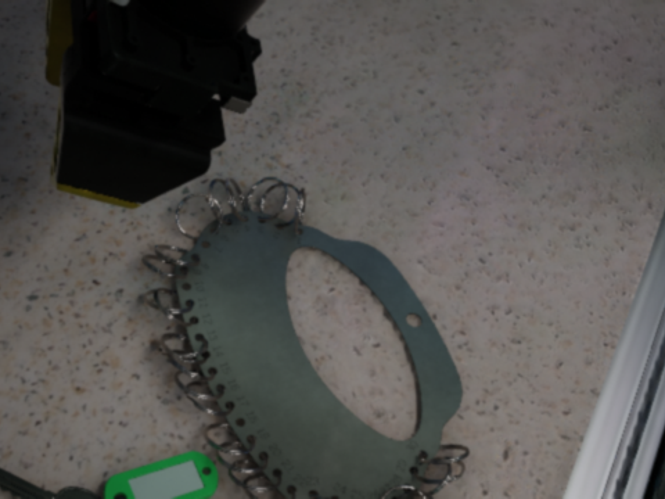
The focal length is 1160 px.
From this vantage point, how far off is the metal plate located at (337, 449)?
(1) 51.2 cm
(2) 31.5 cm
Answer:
(1) 51.2 cm
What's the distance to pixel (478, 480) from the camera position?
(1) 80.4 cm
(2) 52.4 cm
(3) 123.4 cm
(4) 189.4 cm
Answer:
(2) 52.4 cm
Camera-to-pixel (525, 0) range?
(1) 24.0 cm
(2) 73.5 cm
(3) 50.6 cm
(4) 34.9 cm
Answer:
(2) 73.5 cm
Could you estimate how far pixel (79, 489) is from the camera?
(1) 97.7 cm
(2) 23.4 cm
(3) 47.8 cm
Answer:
(3) 47.8 cm
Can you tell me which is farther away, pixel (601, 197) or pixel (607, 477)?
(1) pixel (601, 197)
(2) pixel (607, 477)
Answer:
(1) pixel (601, 197)
